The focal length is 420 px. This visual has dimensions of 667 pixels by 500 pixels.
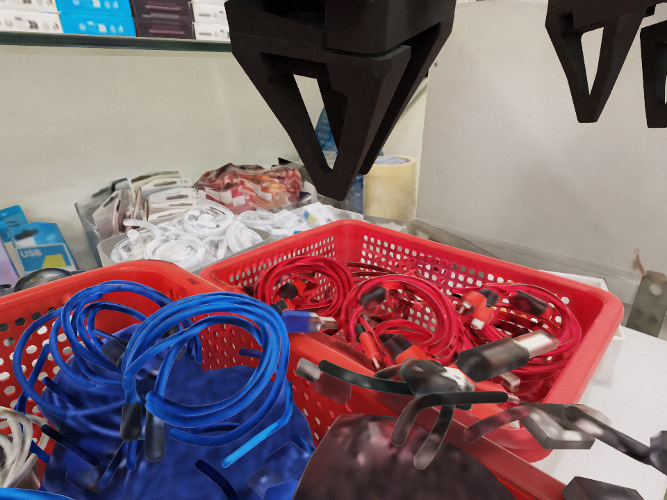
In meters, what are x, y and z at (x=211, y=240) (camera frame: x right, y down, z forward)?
(-0.123, -0.010, 0.420)

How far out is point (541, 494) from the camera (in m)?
0.118

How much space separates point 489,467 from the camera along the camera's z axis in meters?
0.126

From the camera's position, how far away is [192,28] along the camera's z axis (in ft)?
1.399

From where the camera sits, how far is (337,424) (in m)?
0.140

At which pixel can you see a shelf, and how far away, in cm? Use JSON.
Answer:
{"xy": [3, 42], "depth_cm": 26.6}

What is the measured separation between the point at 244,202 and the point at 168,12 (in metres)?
0.263

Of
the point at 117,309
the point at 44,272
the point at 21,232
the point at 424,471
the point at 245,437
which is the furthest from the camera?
the point at 21,232

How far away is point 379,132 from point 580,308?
17.0cm

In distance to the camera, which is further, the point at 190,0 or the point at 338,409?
the point at 190,0

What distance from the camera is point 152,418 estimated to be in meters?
0.138

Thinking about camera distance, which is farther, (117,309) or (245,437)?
(117,309)

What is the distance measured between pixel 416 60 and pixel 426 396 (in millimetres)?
133

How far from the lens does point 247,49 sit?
0.508ft

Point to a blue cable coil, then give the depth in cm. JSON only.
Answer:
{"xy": [154, 435], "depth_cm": 13.4}

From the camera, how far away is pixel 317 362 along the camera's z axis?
16.9cm

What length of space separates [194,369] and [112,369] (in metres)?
0.038

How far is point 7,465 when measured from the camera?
0.161 m

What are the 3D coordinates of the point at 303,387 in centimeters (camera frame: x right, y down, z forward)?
(-1.3, 5.8, 17.7)
